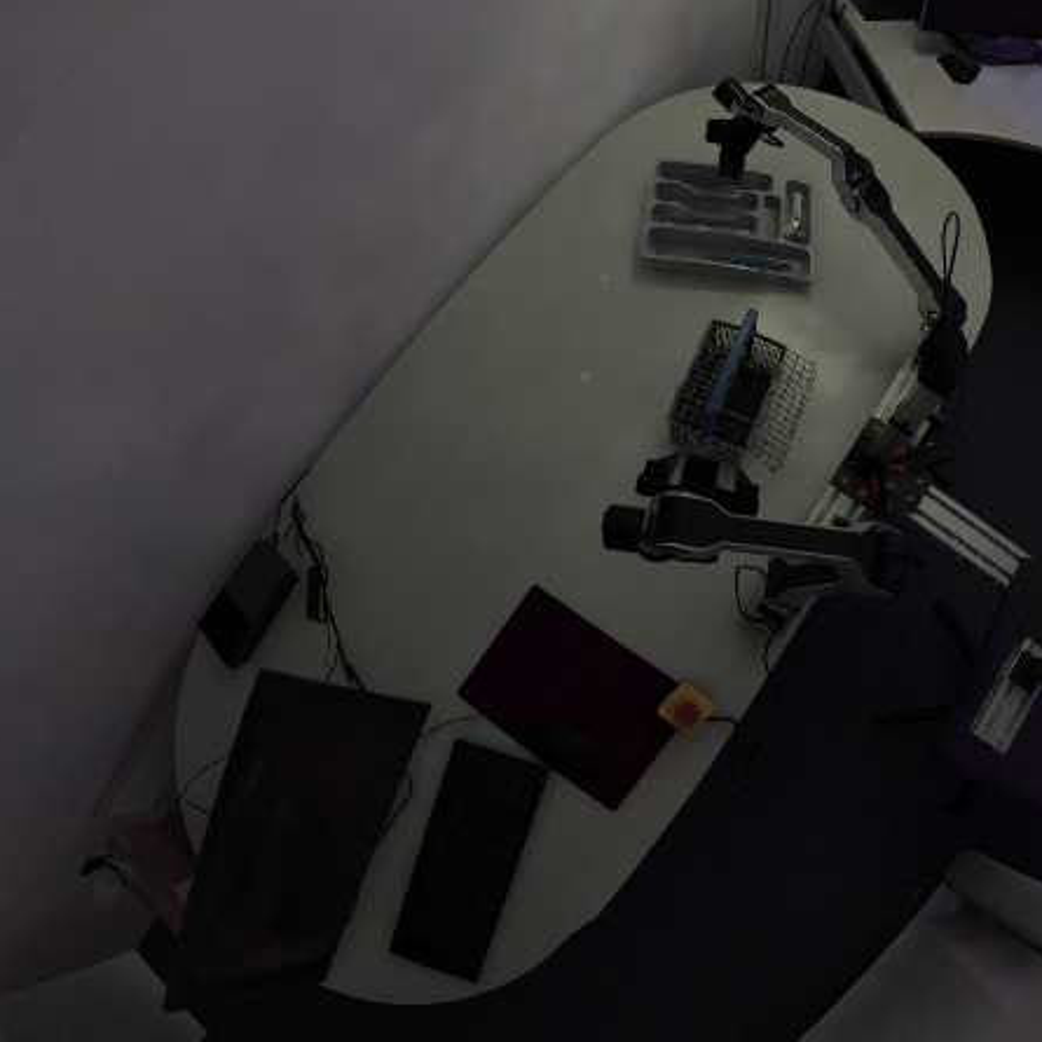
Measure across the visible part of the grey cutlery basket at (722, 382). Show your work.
True span ≈ 15.6 cm
Edge pixels: (690, 365), (769, 402)
Apparent span = √((769 - 690)² + (402 - 365)²) = 87 px
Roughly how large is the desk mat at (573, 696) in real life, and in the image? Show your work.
True span ≈ 35.4 cm
Edge pixels: (494, 640), (657, 756)
Apparent span = √((657 - 494)² + (756 - 640)²) = 200 px
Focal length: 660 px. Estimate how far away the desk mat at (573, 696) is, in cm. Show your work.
Distance from the camera = focal length × true span / apparent span = 660 × 35.4 / 200 = 116.8 cm
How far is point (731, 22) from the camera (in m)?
1.58
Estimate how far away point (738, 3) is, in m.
1.53
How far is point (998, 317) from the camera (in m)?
2.03
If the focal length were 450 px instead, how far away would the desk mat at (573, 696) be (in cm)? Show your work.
Distance from the camera = focal length × true span / apparent span = 450 × 35.4 / 200 = 79.7 cm
